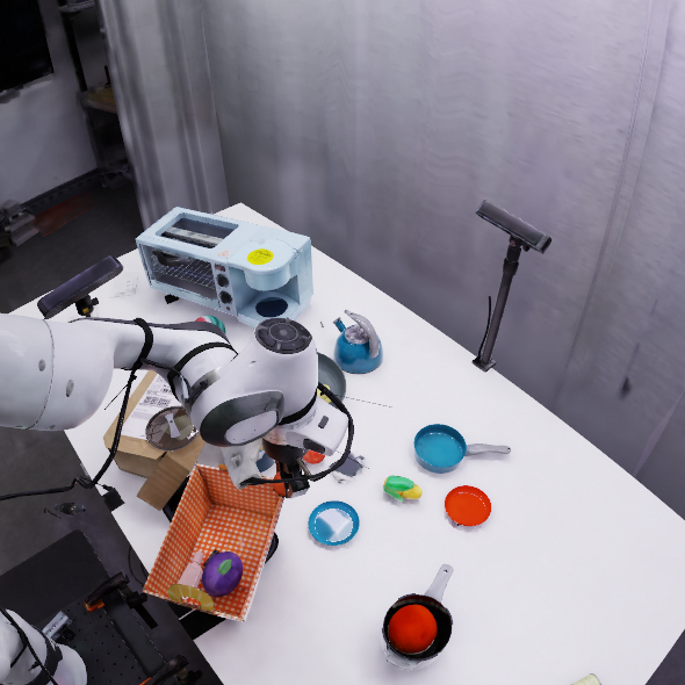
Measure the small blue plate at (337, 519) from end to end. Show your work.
True size ≈ 10.1 cm
Edge pixels: (307, 523), (359, 523)
Apparent size = 359 - 307 = 52 px
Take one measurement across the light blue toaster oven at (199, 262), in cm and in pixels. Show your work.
True size ≈ 49.2 cm
Edge pixels: (138, 249), (313, 288)
Apparent size = sqrt((313 - 138)^2 + (288 - 249)^2) = 179 px
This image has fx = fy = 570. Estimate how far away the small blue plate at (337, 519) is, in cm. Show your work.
Depth = focal length * true size / apparent size = 570 * 10.1 / 52 = 110.7 cm
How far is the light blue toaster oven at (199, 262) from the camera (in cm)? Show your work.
Depth = focal length * true size / apparent size = 570 * 49.2 / 179 = 156.7 cm
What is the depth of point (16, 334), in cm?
47.8
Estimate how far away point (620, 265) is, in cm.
132.0
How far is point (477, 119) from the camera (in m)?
1.422
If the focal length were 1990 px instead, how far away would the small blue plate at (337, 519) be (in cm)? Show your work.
Depth = focal length * true size / apparent size = 1990 * 10.1 / 52 = 386.5 cm
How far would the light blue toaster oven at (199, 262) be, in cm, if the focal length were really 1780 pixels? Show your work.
Depth = focal length * true size / apparent size = 1780 * 49.2 / 179 = 489.3 cm
